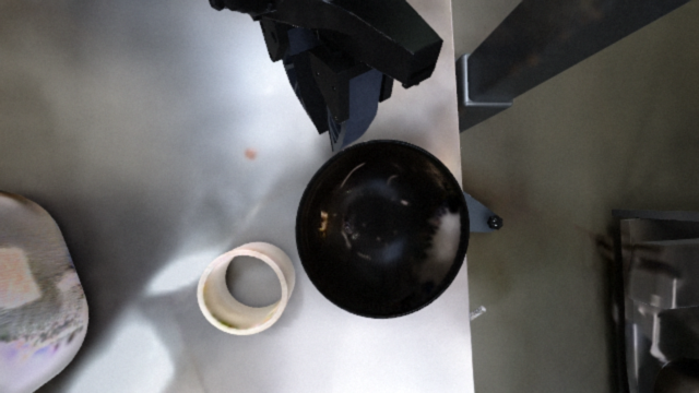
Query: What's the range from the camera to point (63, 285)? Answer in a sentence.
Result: The distance between the lens and point (63, 285) is 250 mm.
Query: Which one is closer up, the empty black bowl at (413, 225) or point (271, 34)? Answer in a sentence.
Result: Depth-wise, of the empty black bowl at (413, 225) and point (271, 34), the nearer is point (271, 34).
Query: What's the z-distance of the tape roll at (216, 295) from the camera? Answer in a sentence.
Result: From the viewpoint of this photo, the tape roll at (216, 295) is 262 mm away.
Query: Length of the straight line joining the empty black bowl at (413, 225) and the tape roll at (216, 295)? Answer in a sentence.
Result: The distance separating the empty black bowl at (413, 225) and the tape roll at (216, 295) is roughly 241 mm.
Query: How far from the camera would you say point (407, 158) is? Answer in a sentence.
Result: The camera sees point (407, 158) at a depth of 253 mm.
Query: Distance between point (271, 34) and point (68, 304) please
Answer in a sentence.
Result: As the crow flies, point (271, 34) to point (68, 304) is 346 mm.
